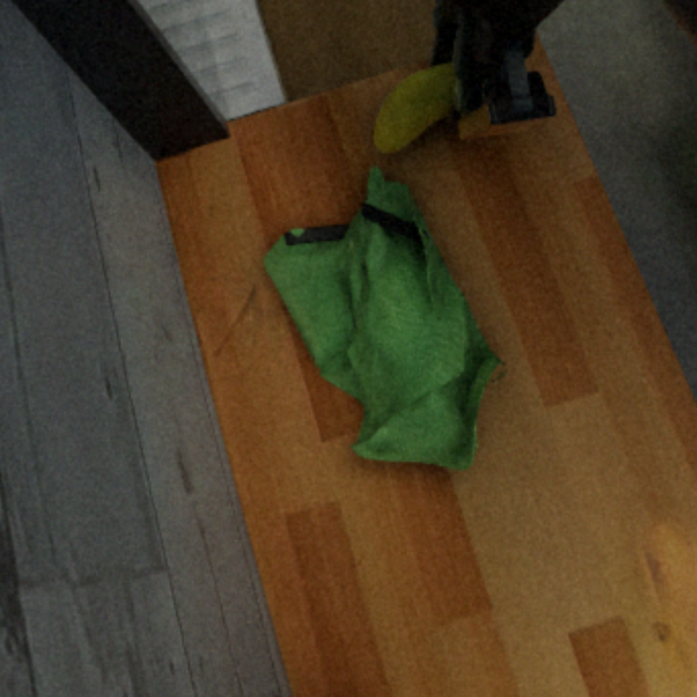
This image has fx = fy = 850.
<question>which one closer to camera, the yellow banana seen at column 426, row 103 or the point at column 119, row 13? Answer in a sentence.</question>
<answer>Comparing how far the yellow banana seen at column 426, row 103 and the point at column 119, row 13 are from the camera, the nearer is the point at column 119, row 13.</answer>
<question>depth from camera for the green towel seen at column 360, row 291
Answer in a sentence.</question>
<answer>From the lens, the green towel seen at column 360, row 291 is about 46.3 cm away.</answer>
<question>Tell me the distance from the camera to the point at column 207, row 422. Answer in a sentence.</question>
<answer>The z-distance from the camera to the point at column 207, row 422 is 45.9 cm.</answer>
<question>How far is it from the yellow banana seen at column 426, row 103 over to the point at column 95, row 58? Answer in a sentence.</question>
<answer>Between the yellow banana seen at column 426, row 103 and the point at column 95, row 58, the distance is 17.7 cm.</answer>
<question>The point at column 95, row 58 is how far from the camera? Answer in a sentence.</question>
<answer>The point at column 95, row 58 is at a depth of 40.3 cm.</answer>
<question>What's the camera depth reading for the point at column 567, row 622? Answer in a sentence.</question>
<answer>The point at column 567, row 622 lies at roughly 43.5 cm from the camera.</answer>
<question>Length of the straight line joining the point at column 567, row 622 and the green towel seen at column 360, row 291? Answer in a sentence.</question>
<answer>The actual distance between the point at column 567, row 622 and the green towel seen at column 360, row 291 is close to 19.9 cm.</answer>
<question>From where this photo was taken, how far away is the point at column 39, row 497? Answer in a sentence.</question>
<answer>Seen from the camera, the point at column 39, row 497 lies at a depth of 26.7 cm.</answer>
